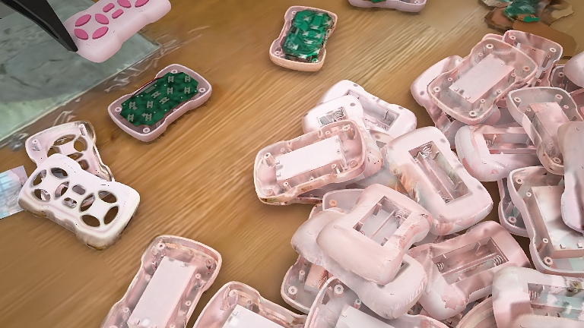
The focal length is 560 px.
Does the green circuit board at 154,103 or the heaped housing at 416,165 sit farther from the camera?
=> green circuit board
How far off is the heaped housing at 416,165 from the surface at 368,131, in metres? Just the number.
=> 0.056
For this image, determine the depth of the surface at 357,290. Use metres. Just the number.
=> 0.352
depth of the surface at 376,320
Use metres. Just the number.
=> 0.352
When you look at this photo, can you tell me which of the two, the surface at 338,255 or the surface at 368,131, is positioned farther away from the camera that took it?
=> surface at 368,131
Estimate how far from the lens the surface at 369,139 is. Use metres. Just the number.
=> 0.439
